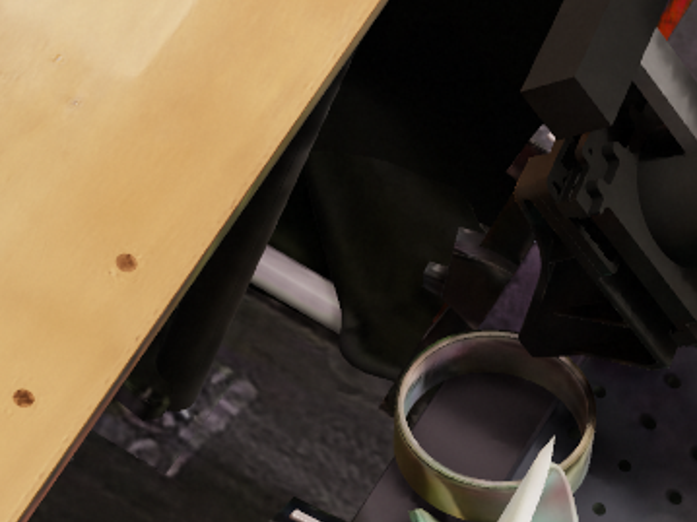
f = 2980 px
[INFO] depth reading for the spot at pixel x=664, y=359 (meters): 1.2
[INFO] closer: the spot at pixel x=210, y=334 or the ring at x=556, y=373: ring at x=556, y=373
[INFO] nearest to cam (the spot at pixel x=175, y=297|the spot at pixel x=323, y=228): spot at pixel x=175, y=297
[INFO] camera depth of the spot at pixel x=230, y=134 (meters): 1.3
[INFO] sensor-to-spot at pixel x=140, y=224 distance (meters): 1.2
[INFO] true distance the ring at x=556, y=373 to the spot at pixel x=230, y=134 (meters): 0.2
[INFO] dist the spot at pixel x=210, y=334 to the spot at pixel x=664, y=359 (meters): 1.0
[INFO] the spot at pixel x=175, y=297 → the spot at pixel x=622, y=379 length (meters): 0.2
